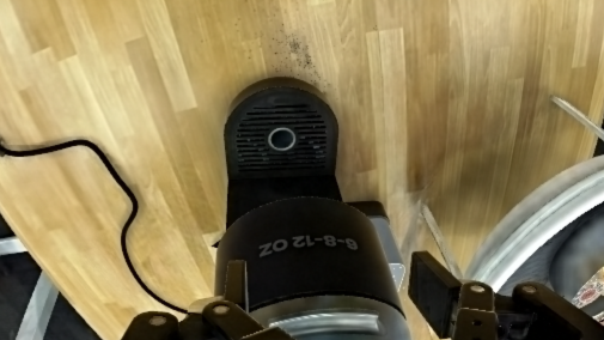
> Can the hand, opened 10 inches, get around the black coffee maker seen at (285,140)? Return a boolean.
True
